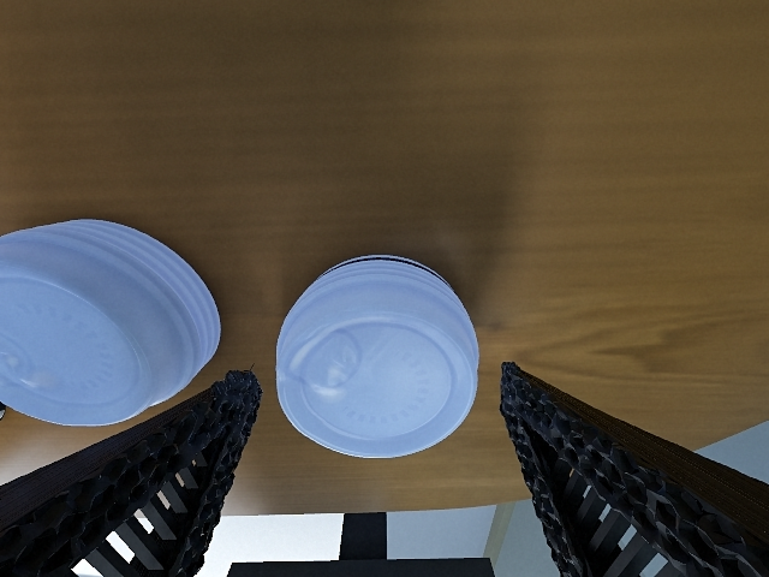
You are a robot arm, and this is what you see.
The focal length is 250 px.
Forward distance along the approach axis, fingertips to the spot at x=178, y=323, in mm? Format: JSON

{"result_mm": 10}

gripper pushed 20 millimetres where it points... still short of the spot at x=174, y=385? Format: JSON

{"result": false}

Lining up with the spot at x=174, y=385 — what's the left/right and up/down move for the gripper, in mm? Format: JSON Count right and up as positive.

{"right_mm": -87, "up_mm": -11}

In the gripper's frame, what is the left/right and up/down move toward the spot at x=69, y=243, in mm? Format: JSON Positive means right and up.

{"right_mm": -103, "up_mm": 50}

